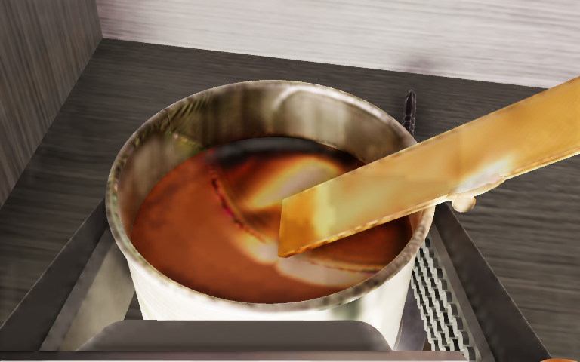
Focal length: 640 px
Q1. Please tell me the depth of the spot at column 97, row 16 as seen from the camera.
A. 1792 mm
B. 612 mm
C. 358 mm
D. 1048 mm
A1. C

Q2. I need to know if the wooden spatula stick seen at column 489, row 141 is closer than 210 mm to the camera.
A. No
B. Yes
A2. B

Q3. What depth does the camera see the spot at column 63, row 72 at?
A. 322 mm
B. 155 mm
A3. A

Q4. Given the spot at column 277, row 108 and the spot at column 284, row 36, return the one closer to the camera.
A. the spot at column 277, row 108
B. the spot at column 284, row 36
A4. A

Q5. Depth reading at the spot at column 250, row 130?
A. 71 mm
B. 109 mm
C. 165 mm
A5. C

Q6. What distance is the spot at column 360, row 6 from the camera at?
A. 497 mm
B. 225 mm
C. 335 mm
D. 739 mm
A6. C

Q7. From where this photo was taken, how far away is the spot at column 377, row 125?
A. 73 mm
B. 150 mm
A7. B

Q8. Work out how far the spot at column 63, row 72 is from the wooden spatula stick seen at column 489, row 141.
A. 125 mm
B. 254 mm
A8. B

